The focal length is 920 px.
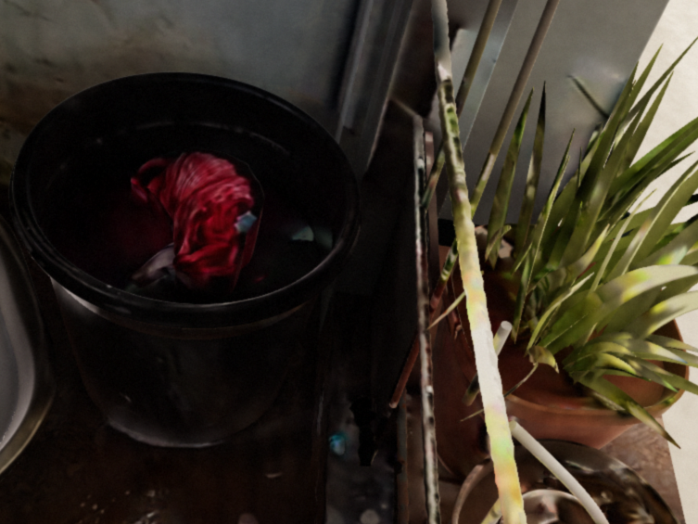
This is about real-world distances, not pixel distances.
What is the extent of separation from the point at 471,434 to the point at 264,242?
375mm

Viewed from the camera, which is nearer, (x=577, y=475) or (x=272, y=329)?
(x=577, y=475)

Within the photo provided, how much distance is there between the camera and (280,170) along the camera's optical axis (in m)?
1.106

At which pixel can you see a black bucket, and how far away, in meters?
(306,222), 1.101 meters

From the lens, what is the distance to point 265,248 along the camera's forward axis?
1061 mm

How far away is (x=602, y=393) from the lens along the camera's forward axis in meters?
0.752

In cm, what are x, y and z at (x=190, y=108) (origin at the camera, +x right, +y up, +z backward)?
(-18.1, 17.6, -108.5)

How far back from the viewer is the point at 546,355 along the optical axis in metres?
0.694

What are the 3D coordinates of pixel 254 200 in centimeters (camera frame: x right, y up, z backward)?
(-9.9, 6.4, -98.3)

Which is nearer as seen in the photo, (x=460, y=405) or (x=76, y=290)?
(x=460, y=405)

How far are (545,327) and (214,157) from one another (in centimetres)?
43.6

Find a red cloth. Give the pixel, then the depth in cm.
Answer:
[211, 250], 96.0 cm

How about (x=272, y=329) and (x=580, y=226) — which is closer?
(x=580, y=226)

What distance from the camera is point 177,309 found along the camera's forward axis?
0.846 metres

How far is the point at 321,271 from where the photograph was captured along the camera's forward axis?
2.969ft

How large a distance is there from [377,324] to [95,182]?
0.362m

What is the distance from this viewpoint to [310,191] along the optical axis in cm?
107.9

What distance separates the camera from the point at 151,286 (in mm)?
993

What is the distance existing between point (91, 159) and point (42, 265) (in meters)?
0.221
